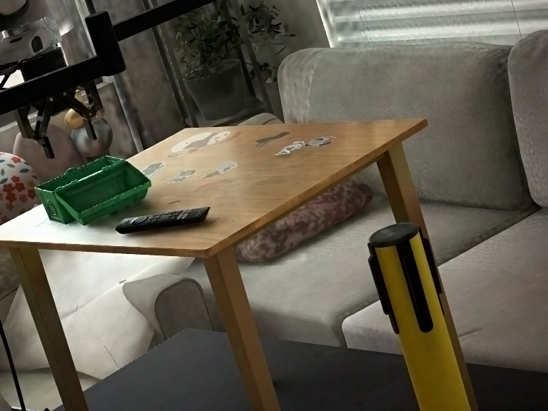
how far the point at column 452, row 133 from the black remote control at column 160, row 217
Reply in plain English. The distance is about 1.42m.
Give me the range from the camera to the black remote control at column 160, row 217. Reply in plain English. Depth: 2.42m.
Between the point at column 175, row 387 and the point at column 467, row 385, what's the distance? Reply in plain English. About 0.74m apart.
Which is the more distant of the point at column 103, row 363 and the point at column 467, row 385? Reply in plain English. The point at column 103, row 363, by depth.
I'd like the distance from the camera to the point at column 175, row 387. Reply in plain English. Estimated at 3.21m.
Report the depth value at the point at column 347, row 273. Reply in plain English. Approximately 3.57m.
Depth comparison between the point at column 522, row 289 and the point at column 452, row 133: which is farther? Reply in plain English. The point at column 452, row 133 is further away.
